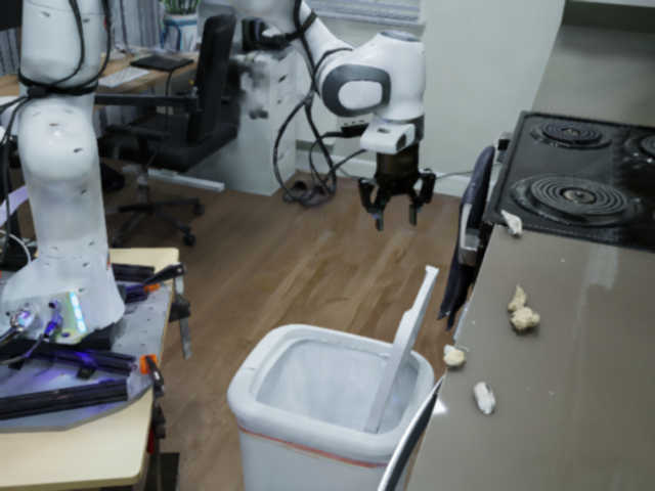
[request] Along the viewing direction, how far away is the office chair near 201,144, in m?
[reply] Approx. 2.80 meters.
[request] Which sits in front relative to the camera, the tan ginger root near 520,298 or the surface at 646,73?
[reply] The tan ginger root near 520,298.
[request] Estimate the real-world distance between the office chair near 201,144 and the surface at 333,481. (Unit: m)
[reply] Approx. 1.79 meters.
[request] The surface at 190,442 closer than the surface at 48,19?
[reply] No.
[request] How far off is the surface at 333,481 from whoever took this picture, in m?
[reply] Approx. 1.33 meters.
